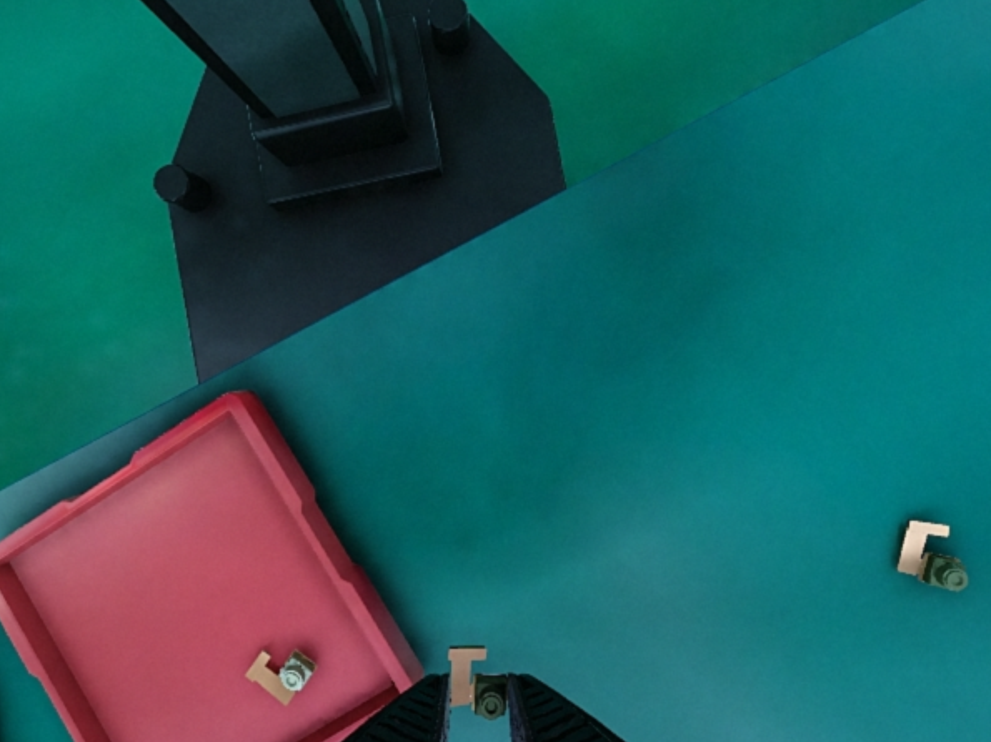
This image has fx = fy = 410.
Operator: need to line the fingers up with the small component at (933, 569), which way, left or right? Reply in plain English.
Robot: The lateral correction needed for the small component at (933, 569) is to the right.
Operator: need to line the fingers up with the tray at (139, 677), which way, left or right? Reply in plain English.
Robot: The lateral correction needed for the tray at (139, 677) is to the left.
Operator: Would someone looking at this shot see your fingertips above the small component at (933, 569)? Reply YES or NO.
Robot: NO.
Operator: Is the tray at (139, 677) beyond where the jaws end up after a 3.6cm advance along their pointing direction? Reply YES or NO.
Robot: NO
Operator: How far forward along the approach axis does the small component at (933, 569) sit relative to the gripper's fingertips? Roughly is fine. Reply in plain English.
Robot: Projected onto the approach axis, the distance from the fingertips to the small component at (933, 569) comes to 1cm.
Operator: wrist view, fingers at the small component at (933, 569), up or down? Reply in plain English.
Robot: In the camera picture, the jaws need to travel toward the small component at (933, 569) by going up.
